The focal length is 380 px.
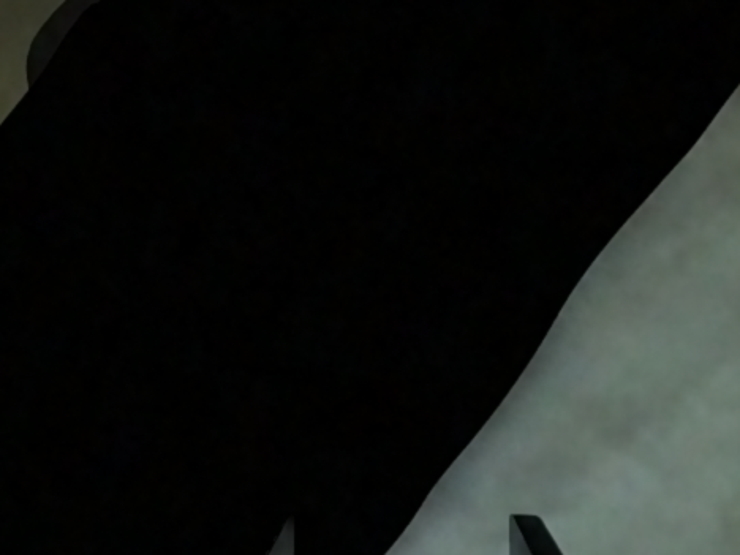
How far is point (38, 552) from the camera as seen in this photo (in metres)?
0.135

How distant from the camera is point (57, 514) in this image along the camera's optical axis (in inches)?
5.31

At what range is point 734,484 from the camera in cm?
13.6

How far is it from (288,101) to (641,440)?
19.6 centimetres

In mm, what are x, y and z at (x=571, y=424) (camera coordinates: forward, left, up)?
(157, -91, -66)

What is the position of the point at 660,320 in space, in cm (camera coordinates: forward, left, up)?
(15.4, -12.9, -1.9)

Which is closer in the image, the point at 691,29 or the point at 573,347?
the point at 691,29

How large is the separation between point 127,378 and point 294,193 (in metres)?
0.085

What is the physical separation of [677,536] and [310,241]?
0.621ft

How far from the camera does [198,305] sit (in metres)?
0.138

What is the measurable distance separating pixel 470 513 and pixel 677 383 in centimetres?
10.7

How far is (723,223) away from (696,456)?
10.1 cm

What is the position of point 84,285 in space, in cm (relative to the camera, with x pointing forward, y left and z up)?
(14.0, 9.6, -0.3)

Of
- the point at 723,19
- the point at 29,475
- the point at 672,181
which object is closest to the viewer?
the point at 723,19

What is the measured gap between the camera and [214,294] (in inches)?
5.43

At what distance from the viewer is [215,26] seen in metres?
0.150

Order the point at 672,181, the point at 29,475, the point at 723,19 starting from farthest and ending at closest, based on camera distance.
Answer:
the point at 672,181, the point at 29,475, the point at 723,19

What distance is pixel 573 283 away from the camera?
134 millimetres

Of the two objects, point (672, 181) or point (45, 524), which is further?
point (672, 181)

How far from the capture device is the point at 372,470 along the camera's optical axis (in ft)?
0.462

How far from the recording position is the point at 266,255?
0.452 feet

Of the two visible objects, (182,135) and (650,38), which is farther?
(182,135)
